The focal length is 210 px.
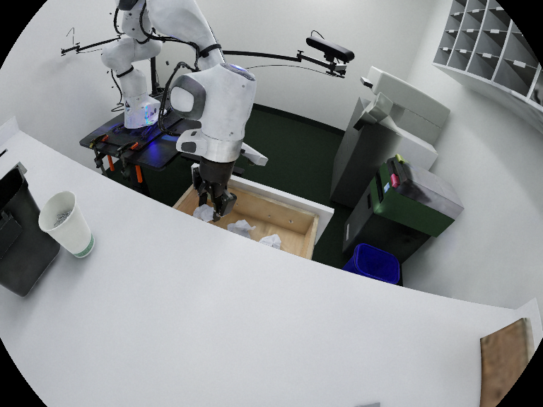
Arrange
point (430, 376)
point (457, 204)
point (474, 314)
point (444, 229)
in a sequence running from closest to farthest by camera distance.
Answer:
1. point (430, 376)
2. point (474, 314)
3. point (457, 204)
4. point (444, 229)

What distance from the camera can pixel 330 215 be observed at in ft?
1.773

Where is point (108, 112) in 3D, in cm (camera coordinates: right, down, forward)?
(-133.1, -74.2, 122.5)

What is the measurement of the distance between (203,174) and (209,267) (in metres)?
0.192

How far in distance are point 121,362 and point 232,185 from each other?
49.4 centimetres

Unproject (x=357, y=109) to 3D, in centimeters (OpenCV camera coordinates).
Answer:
(75.6, -82.4, 160.4)

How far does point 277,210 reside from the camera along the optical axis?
22.39 inches

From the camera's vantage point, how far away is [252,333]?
26.4 cm

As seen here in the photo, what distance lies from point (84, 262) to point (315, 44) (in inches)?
30.47

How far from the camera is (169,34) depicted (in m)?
0.314

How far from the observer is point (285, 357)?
244 mm

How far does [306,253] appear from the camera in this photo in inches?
18.20

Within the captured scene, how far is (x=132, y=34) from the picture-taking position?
418 millimetres

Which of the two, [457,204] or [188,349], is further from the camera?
[457,204]

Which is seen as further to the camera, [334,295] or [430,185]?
[430,185]

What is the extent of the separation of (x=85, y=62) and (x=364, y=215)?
2.170 m

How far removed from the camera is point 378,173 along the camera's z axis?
111.8 centimetres
